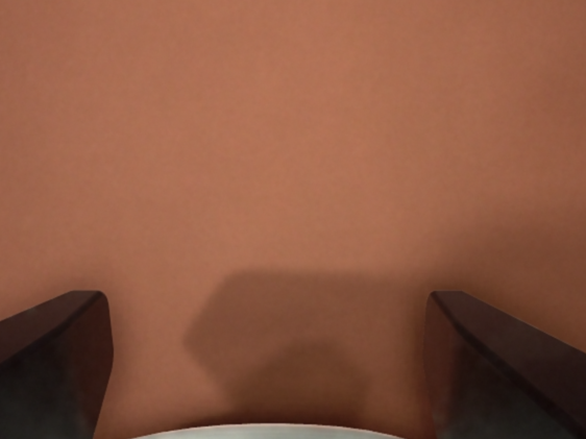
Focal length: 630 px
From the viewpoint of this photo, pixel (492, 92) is 95 millimeters away.
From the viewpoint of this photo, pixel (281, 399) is 87 millimeters away.
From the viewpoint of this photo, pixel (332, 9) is 98 millimeters away.
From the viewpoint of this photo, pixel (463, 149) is 94 millimeters away.
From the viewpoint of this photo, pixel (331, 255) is 91 millimeters away.
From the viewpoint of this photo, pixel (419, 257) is 91 millimeters away.
